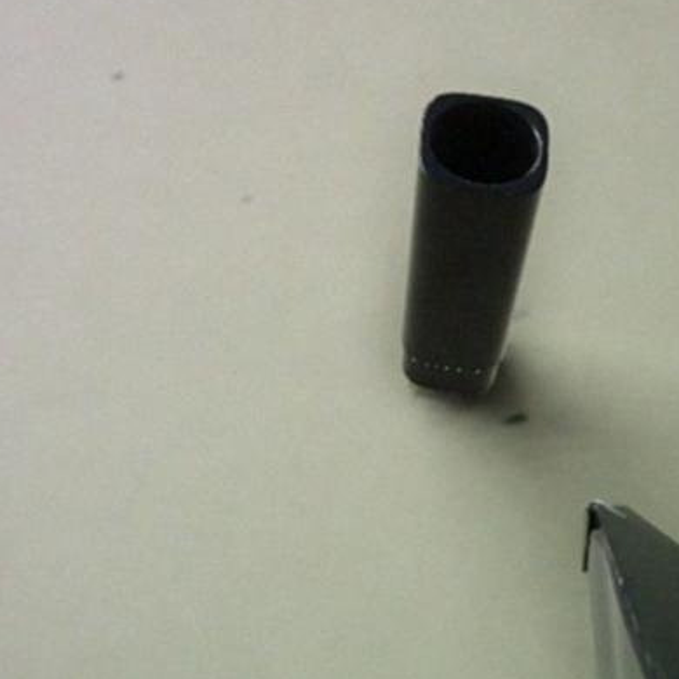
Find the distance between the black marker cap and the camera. 10.7cm
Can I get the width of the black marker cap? 1.0cm
